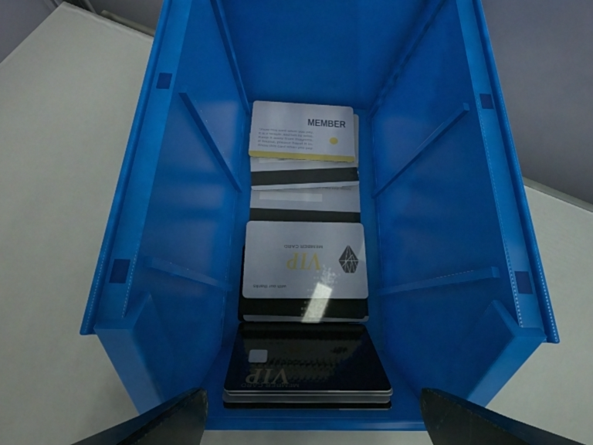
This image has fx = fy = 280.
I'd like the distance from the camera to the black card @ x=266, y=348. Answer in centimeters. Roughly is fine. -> 17
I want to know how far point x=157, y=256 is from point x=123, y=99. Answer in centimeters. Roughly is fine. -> 21
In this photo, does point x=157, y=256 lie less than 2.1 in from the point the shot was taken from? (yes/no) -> no
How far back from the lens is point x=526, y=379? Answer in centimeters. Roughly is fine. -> 20
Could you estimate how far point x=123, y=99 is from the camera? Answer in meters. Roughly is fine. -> 0.25
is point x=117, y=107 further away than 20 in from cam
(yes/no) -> no
